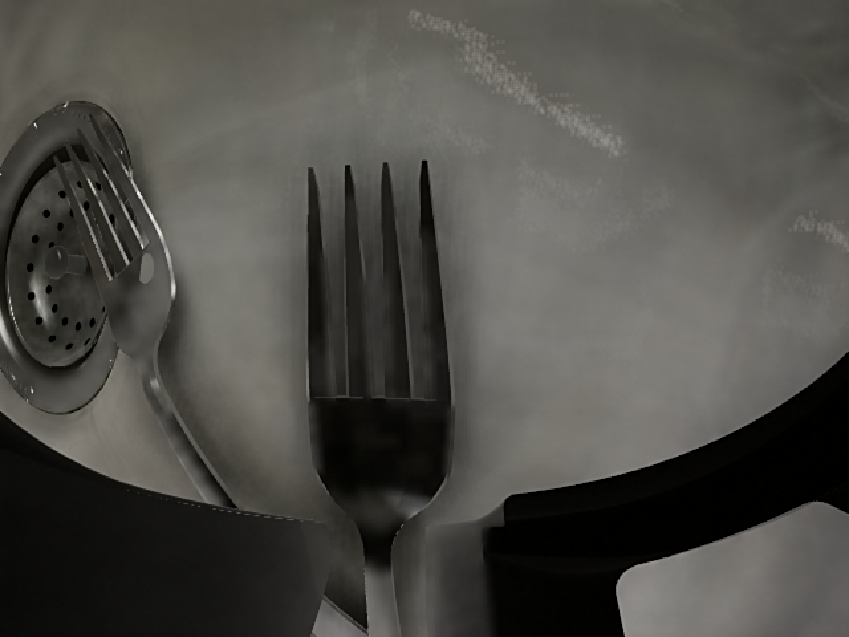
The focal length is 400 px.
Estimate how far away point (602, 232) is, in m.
0.08
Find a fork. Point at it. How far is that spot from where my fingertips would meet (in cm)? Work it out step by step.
Where the fingertips would meet: pixel (376, 542), depth ≈ 7.5 cm
Fork: pixel (406, 433), depth ≈ 8.0 cm
Forward = object depth − fingertip depth = 8.0 − 7.5 = 0.5 cm
Right of the fingertips ≈ 0.7 cm
Down from the fingertips ≈ -2.4 cm
Total distance = √(forward² + right² + down²) = √(0.5² + 0.7² + (-2.4)²) = 2.5 cm
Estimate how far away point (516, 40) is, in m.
0.07
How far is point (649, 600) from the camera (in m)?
0.08
